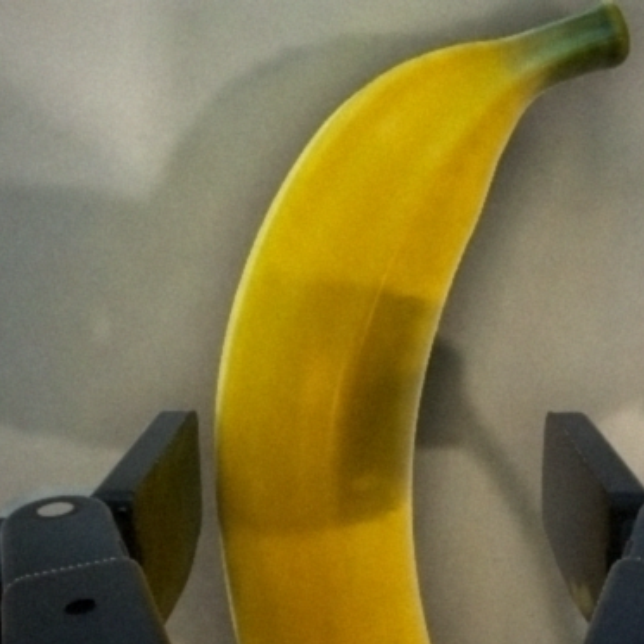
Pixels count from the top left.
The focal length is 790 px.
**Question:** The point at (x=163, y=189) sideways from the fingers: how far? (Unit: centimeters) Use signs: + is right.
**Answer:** -4.0

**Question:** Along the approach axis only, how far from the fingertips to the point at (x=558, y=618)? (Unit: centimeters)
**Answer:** 1.8

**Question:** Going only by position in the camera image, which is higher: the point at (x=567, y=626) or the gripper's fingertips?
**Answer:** the gripper's fingertips

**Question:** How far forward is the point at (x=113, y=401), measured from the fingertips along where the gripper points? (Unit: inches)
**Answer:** 0.7

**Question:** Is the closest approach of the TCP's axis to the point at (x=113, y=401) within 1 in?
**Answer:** nope

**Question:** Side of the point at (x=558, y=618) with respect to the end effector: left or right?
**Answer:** right

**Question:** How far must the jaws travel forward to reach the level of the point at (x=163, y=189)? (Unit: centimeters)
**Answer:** 1.8

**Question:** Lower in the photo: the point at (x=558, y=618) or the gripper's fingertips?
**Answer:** the point at (x=558, y=618)

